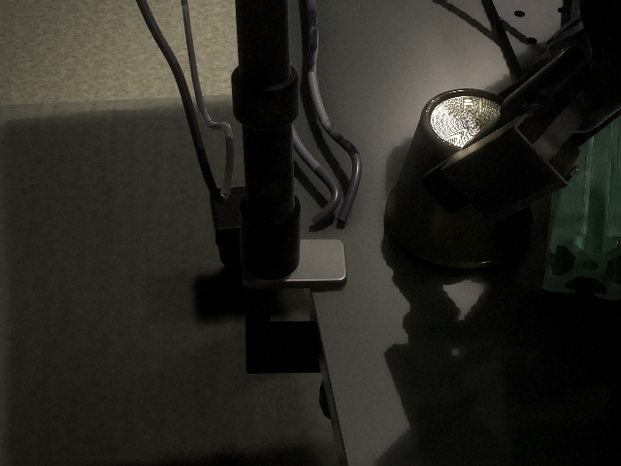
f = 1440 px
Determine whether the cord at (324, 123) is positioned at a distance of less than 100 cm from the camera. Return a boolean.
True
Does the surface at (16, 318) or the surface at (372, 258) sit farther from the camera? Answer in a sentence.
The surface at (16, 318) is farther.
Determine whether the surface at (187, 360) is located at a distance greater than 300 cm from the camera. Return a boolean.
False
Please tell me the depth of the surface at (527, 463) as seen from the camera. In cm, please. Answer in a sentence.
Its depth is about 60.6 cm.
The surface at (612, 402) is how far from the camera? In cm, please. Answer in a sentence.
The surface at (612, 402) sits about 63.0 cm away.
